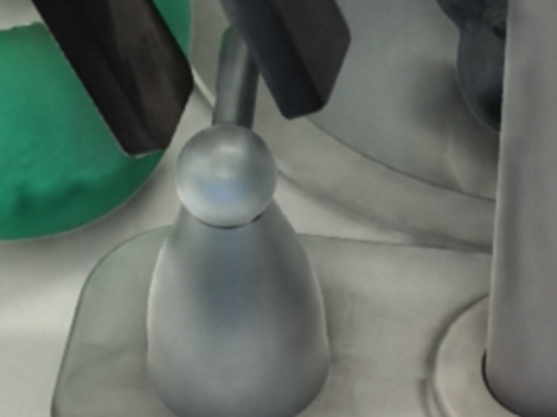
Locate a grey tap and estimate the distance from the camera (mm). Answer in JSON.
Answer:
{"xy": [551, 162], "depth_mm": 356}

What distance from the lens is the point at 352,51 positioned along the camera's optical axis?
54.8 centimetres

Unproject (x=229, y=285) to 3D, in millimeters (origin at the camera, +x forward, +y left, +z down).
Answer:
(387, 7, 12)

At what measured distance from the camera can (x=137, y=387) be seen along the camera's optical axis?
41.3cm

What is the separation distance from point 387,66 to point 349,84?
13 mm

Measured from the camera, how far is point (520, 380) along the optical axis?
39.4cm

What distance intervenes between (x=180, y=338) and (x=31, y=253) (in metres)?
0.065

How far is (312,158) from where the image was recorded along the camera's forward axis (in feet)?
1.512

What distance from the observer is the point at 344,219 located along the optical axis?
0.456m

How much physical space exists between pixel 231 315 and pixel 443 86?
0.177m

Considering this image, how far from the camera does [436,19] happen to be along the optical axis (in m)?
0.561

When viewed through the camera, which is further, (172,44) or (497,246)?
(172,44)

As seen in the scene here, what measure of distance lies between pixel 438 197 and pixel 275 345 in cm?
7.0

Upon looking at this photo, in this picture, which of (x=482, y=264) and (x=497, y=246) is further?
(x=482, y=264)

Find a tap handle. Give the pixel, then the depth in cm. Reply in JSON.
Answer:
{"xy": [226, 303], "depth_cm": 38.8}

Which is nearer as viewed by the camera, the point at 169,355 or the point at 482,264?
the point at 169,355

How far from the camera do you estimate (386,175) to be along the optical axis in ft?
1.501

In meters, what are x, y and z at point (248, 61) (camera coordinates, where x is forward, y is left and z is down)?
(0.395, 0.005, -0.023)

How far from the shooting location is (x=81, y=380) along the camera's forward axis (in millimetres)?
414
